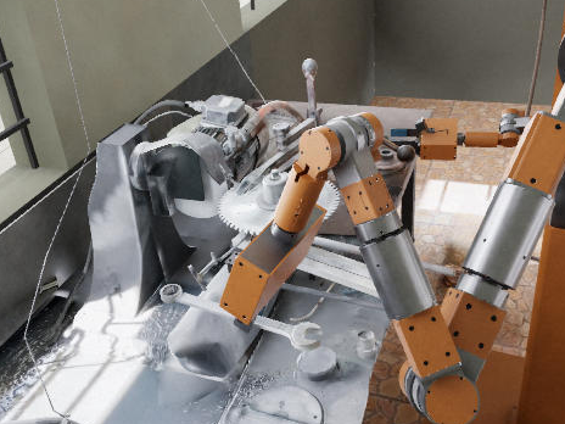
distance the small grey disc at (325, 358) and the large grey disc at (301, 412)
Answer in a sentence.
My estimate is 106 mm.
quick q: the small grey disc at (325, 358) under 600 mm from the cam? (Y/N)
N
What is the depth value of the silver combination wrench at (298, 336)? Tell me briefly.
About 855 mm.
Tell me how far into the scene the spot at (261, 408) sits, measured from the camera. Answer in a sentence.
The spot at (261, 408) sits about 1108 mm away.
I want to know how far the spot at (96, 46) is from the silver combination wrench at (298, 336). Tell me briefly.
approx 965 mm
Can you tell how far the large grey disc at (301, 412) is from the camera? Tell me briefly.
Approximately 1089 mm.
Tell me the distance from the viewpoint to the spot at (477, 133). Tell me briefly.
About 1704 mm.
